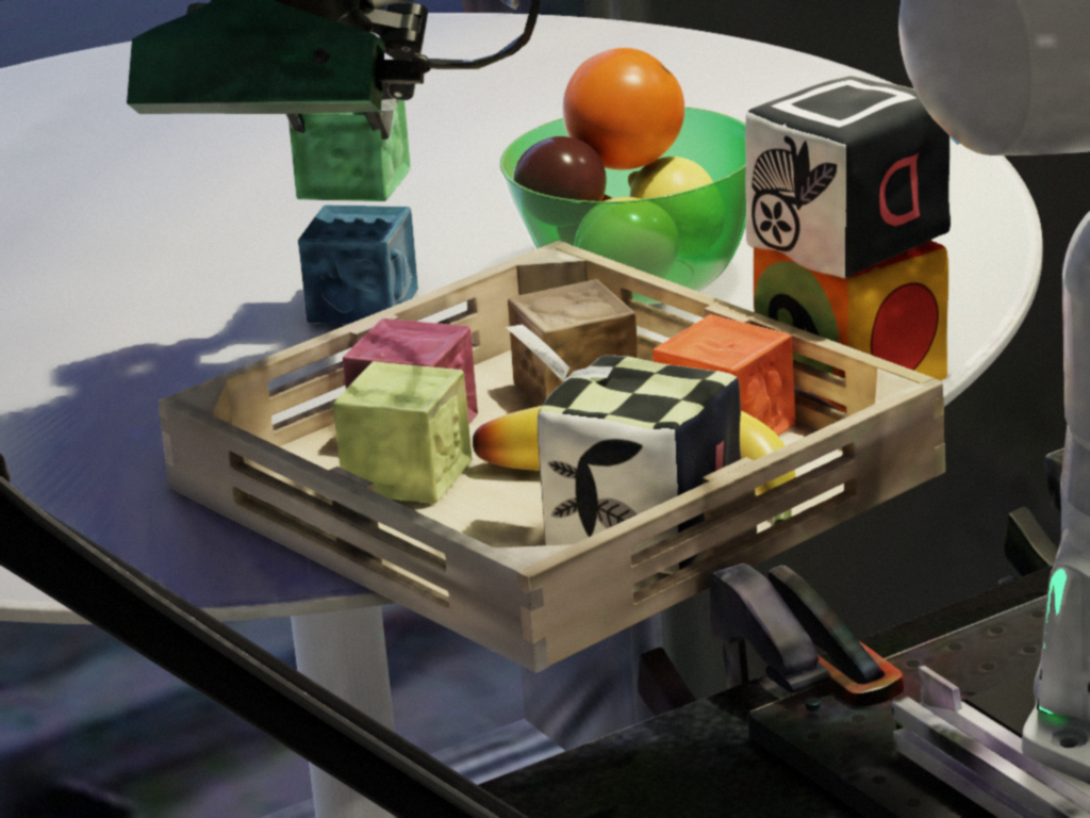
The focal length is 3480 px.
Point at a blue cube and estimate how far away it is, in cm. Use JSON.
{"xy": [346, 265], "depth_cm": 201.3}
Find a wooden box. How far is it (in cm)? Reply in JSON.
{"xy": [558, 604], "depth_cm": 163.6}
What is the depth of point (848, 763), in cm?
159.8
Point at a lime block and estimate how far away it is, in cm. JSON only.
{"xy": [419, 438], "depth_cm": 179.3}
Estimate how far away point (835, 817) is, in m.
1.583
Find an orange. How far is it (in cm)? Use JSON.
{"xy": [643, 93], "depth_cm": 202.0}
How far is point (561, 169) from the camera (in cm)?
200.6
